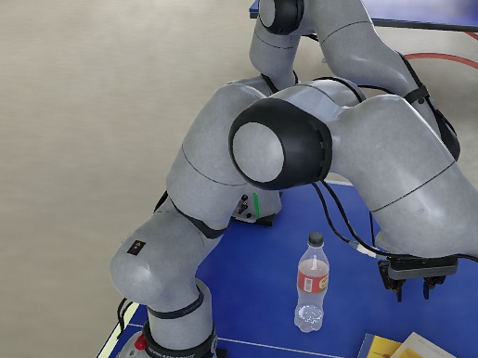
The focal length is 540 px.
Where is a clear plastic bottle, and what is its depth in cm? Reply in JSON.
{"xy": [316, 274], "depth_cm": 109.9}
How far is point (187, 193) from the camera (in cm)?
74.1
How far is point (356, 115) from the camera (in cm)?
58.4
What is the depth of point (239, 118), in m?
0.591
